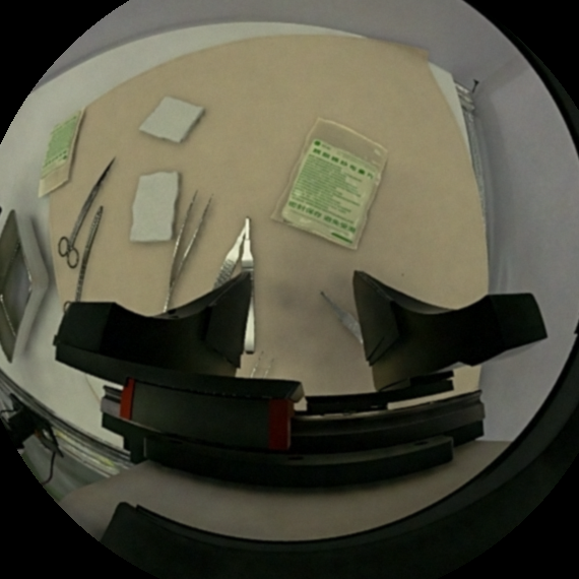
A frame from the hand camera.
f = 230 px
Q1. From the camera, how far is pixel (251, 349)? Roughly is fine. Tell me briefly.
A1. Pixel (251, 349) appears at a camera distance of 9 inches.

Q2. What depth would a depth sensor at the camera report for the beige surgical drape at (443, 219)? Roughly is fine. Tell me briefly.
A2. The range from the camera to the beige surgical drape at (443, 219) is 9 inches.

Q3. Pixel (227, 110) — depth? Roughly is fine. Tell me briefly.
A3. The z-distance from the camera to pixel (227, 110) is 7 inches.

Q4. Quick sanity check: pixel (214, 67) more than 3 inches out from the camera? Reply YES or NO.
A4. YES.

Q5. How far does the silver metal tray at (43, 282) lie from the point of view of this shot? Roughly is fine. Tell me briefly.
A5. The distance between the lens and the silver metal tray at (43, 282) is 7 inches.

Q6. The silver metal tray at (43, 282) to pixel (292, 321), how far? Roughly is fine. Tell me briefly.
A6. The 3D distance between the silver metal tray at (43, 282) and pixel (292, 321) comes to 14 inches.

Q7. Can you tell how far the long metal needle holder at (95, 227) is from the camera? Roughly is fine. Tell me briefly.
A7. The distance between the lens and the long metal needle holder at (95, 227) is 7 inches.

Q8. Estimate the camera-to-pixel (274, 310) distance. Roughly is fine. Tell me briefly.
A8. Pixel (274, 310) appears at a camera distance of 9 inches.

